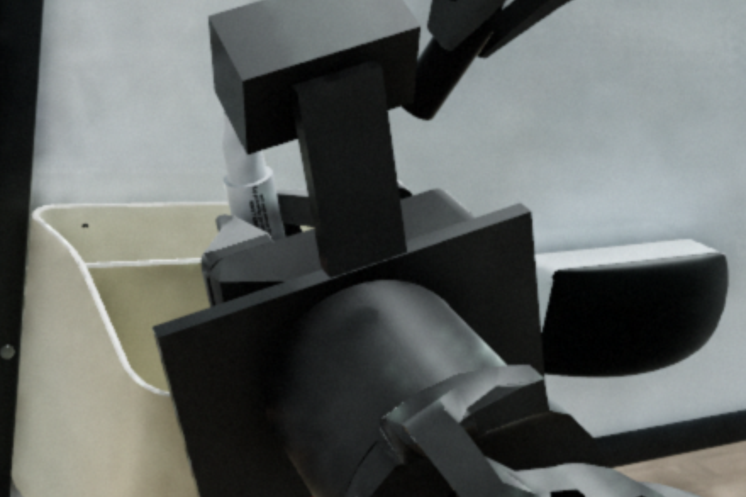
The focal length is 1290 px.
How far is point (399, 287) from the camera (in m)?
0.326
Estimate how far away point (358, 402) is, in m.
0.293
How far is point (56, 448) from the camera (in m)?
0.445
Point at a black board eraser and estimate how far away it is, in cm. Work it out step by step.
Position in the image: (621, 336)
Endpoints: (628, 244), (641, 373)
Size in pixels = √((641 - 628)² + (373 - 244)²) = 130 px
Actual size ≈ 6.3 cm
Distance from the camera = focal length · actual size / size in pixels = 1290 · 6.3 / 130 = 62.5 cm
